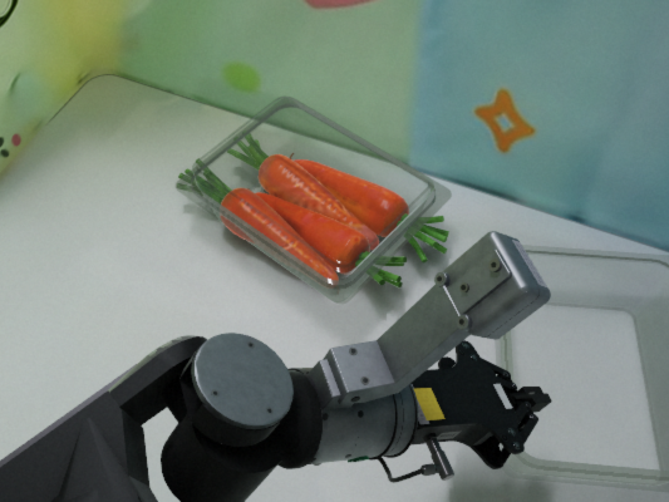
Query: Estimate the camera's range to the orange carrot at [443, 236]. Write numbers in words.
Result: Seventy-two centimetres
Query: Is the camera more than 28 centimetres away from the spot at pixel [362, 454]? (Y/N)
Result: Y
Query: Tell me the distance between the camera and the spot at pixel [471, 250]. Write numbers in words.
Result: Forty-one centimetres
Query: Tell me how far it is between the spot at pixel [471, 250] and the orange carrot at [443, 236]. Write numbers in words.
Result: Thirty-two centimetres
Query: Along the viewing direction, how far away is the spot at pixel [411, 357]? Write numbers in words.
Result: Forty-two centimetres
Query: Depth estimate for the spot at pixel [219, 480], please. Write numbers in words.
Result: Forty centimetres
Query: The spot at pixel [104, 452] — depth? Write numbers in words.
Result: Thirty-nine centimetres
